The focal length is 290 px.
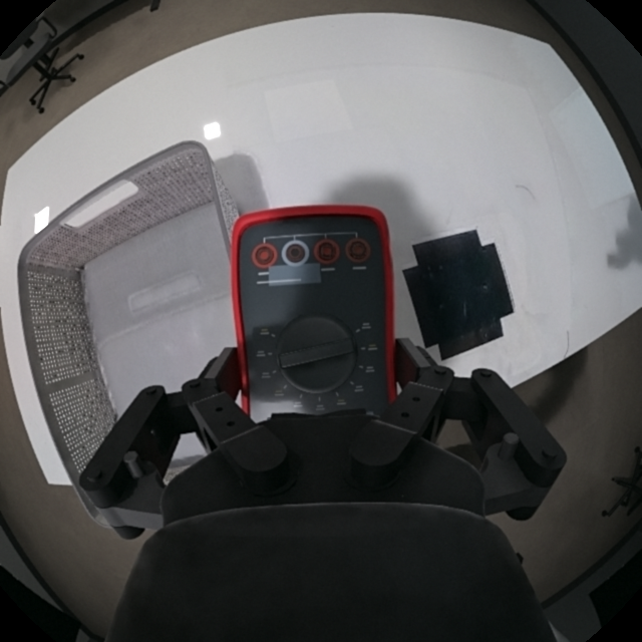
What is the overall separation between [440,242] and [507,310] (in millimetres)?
139

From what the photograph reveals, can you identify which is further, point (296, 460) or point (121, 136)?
point (121, 136)

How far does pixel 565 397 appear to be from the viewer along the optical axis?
1.123 meters

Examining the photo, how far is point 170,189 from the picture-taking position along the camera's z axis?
0.273 m

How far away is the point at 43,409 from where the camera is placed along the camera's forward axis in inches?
8.34

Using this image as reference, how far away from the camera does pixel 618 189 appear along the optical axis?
1.155ft

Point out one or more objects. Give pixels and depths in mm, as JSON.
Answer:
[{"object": "gray container", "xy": [175, 326], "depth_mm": 339}]

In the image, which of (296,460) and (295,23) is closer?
(296,460)

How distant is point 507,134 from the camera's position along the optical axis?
0.347 m

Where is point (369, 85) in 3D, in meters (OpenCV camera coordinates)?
(0.077, -0.373, 0.344)

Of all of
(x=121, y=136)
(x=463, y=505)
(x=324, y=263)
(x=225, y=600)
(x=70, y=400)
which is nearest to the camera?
(x=225, y=600)

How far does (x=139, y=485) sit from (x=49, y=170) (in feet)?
2.205

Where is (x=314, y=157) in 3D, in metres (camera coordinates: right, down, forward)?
(-0.009, -0.220, 0.344)

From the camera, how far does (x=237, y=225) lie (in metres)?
0.140

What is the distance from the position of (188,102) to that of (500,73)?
0.603 m

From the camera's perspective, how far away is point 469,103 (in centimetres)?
34.6

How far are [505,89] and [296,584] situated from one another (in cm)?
68.3

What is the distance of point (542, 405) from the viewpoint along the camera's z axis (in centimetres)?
112.0
